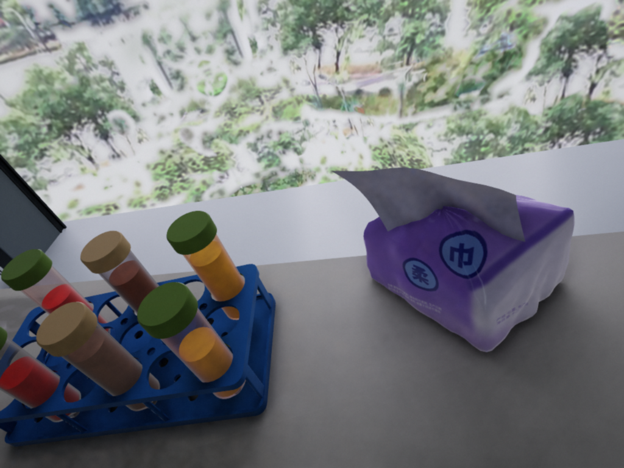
farther from lens, the point at (188, 425) or the purple tissue pack @ (458, 270): point at (188, 425)
the tube @ (22, 378) z-depth (centimetres): 30.1
distance between the tube @ (22, 378) and the purple tissue pack @ (458, 270) (centimetres): 30.6
